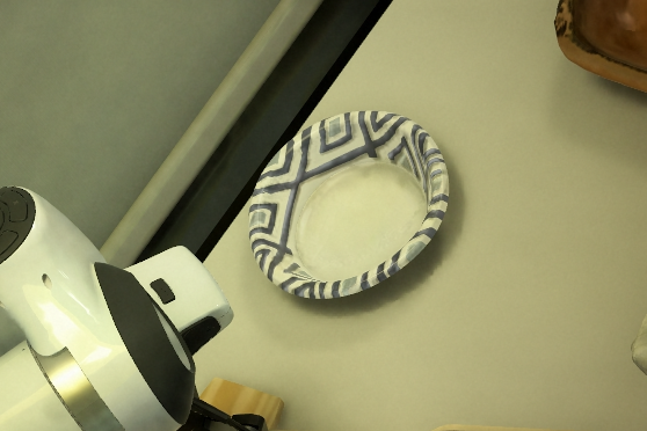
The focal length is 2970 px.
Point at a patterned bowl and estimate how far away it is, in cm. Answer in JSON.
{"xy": [341, 232], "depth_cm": 210.8}
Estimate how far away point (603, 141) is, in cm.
205.5
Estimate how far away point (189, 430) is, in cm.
189.5
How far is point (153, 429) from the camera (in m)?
1.713
